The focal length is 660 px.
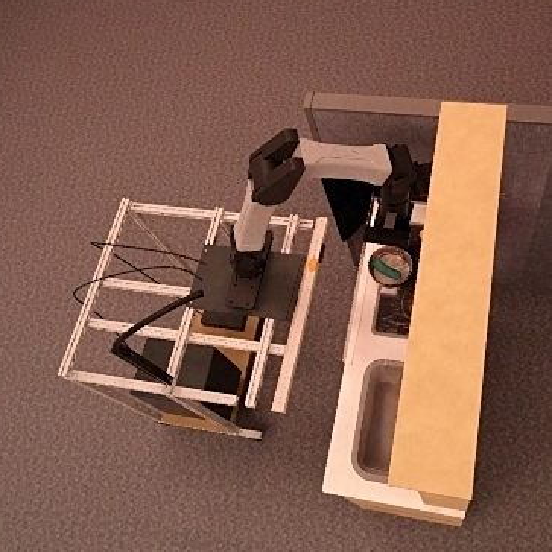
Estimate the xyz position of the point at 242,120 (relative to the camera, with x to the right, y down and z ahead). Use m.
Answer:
(-0.128, -0.605, 2.550)

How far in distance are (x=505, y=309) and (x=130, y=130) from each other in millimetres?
1601

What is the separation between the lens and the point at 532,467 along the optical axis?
1843 millimetres

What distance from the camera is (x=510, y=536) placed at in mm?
1796

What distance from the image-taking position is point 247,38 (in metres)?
2.711

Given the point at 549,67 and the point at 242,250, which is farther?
the point at 549,67

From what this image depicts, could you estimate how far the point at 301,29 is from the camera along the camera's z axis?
2.664 meters

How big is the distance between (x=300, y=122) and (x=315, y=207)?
38.1 cm

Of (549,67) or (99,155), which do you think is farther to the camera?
(99,155)

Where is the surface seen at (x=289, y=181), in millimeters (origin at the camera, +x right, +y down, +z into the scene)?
(25, -167, 1159)

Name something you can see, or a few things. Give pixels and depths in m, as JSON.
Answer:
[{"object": "silver metal pot", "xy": [393, 253], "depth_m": 1.479}]

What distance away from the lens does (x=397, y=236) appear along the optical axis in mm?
1298

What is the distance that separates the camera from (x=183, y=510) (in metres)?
2.042

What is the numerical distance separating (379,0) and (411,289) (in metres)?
1.672

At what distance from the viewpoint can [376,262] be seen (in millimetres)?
1454

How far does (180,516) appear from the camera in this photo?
6.685 ft

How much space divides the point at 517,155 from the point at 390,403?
0.609 m
